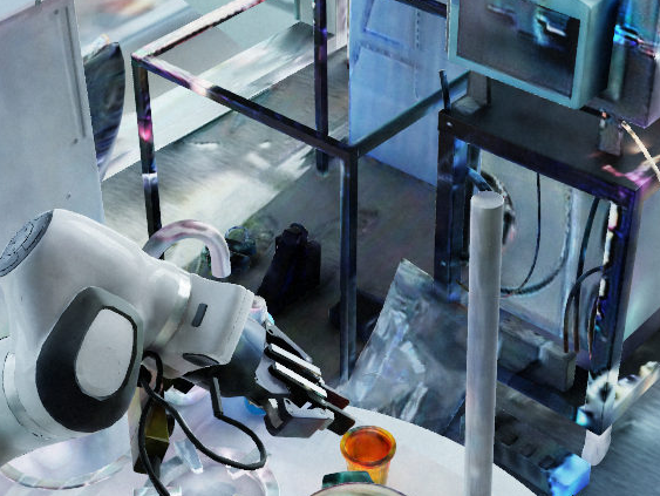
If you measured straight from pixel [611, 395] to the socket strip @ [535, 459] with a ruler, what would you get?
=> 0.22 m
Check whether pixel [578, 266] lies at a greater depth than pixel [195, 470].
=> Yep
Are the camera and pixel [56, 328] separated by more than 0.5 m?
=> Yep
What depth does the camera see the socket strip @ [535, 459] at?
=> 2.97 m
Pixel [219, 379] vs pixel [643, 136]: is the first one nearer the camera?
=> Yep
